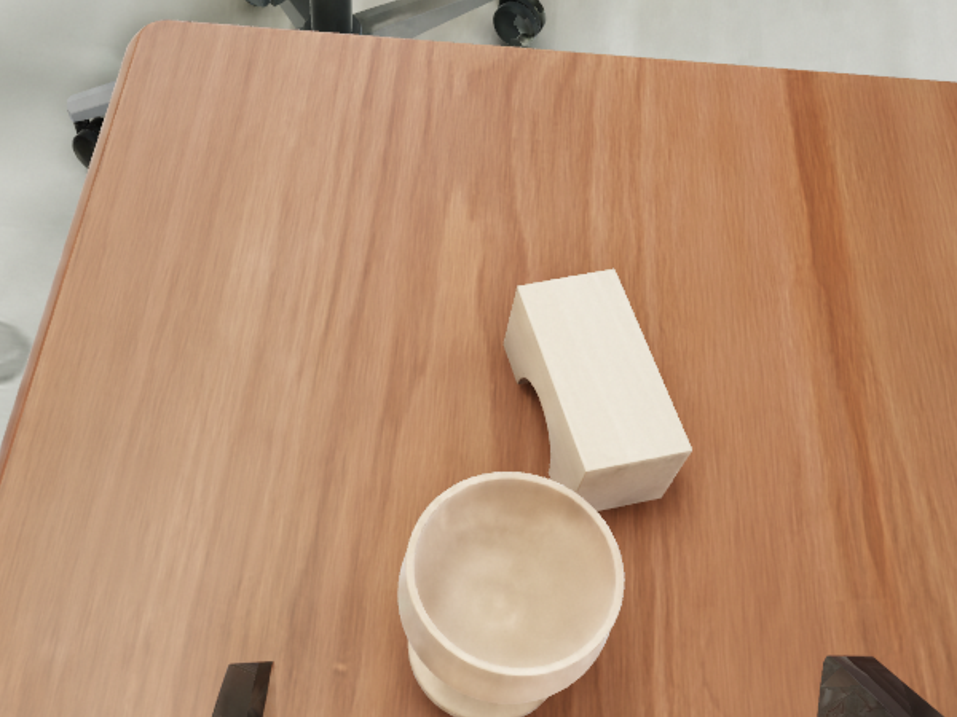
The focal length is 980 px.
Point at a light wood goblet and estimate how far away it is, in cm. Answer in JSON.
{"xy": [506, 539], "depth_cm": 23.1}
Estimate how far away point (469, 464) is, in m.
0.284
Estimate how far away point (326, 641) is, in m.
0.259
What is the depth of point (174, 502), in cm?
27.7
